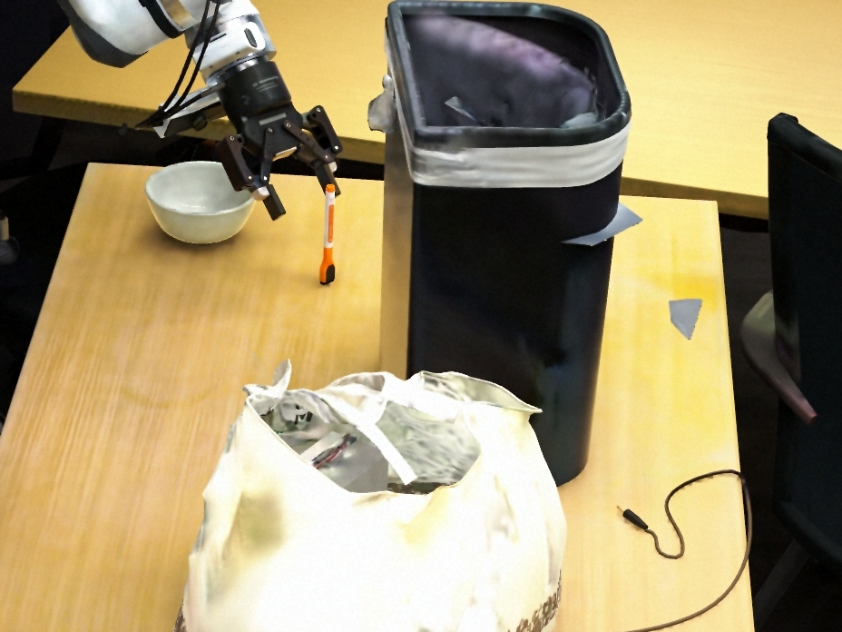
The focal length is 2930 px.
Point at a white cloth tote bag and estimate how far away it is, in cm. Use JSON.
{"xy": [353, 543], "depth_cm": 253.3}
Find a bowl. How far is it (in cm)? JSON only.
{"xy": [196, 187], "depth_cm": 342.1}
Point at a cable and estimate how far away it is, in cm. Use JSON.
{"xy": [639, 521], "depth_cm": 290.7}
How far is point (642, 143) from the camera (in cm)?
363.7
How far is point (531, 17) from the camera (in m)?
2.999
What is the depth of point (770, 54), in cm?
389.0
